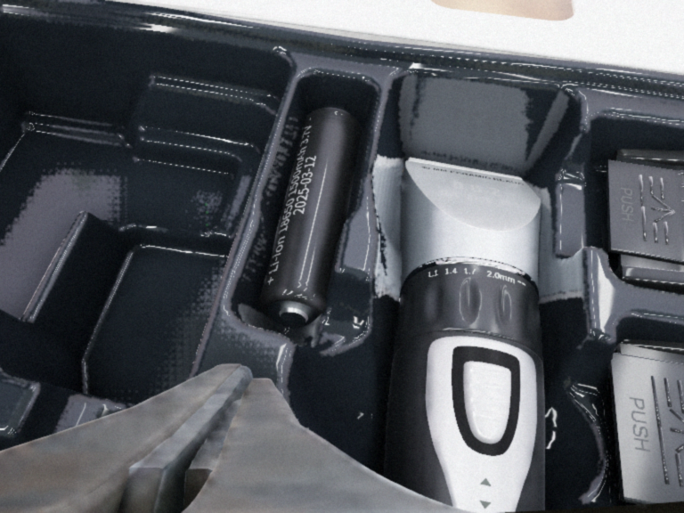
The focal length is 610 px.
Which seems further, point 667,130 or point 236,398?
point 667,130

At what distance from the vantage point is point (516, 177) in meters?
0.197

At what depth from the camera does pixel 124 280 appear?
0.174m

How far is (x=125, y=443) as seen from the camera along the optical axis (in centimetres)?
4.8

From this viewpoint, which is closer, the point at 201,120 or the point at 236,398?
the point at 236,398

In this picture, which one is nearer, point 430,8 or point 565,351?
point 565,351

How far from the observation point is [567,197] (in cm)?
17.3

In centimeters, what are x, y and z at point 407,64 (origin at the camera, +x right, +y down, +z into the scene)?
(1.9, -5.6, 17.9)

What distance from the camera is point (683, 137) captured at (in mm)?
174

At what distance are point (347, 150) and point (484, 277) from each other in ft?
0.175

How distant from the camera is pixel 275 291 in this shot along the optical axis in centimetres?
14.3

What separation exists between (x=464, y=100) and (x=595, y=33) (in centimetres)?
4.3

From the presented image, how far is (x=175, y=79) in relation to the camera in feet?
0.625

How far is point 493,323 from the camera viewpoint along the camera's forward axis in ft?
0.460

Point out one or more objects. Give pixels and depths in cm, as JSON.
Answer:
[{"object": "black cylindrical battery", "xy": [328, 194], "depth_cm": 16.0}]

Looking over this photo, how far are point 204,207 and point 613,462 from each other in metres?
0.130

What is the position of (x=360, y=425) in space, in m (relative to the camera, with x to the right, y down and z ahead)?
(0.004, 0.039, 0.142)

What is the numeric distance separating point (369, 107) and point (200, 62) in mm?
54
